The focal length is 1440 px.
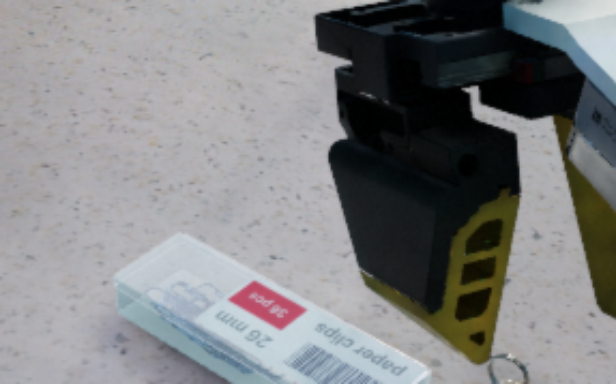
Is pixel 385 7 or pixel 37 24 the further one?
pixel 37 24

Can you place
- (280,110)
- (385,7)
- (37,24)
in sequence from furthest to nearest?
(37,24)
(280,110)
(385,7)

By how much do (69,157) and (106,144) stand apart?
17mm

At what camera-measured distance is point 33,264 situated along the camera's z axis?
1.782ft

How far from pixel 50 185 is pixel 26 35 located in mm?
123

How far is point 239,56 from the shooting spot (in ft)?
2.182

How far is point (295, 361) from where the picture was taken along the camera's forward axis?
0.472m

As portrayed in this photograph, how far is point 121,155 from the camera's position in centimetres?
60.1

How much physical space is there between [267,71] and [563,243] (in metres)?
0.172

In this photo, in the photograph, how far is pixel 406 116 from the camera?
1.210 ft

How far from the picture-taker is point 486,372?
1.620ft

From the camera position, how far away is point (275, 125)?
61.9cm

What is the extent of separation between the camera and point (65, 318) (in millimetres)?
518

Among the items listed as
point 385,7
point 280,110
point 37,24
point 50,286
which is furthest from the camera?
point 37,24

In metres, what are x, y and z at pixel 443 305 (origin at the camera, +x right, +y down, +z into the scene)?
(0.035, 0.030, 0.377)

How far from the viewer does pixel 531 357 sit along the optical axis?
50.0 centimetres

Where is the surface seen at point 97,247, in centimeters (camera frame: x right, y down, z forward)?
(-8.0, 2.1, 55.1)

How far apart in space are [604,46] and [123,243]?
0.273 metres

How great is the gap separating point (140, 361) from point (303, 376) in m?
0.065

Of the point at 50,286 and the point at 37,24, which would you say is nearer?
the point at 50,286

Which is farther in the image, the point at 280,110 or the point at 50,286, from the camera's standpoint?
the point at 280,110

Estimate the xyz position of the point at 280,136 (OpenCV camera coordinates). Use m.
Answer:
(-0.012, -0.024, 0.612)

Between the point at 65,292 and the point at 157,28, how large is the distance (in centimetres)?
19.4
